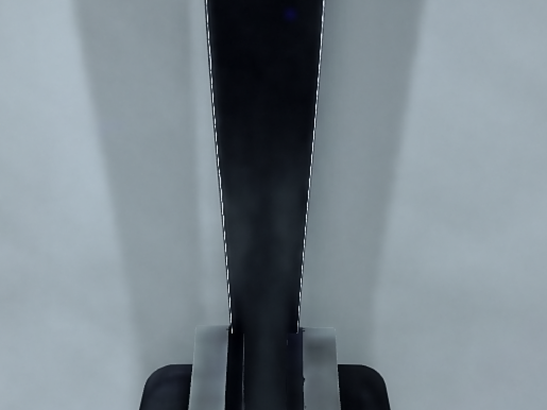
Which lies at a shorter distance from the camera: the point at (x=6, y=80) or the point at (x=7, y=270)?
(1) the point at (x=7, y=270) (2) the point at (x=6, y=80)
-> (2)
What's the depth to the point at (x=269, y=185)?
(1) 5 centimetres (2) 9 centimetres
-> (2)
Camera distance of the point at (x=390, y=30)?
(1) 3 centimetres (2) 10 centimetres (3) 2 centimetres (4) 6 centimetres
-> (2)
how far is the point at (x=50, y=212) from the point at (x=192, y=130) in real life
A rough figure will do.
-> 3 centimetres
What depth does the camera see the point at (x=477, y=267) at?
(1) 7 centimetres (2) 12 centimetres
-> (2)
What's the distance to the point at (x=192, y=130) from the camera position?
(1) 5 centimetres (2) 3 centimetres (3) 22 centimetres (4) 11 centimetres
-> (4)
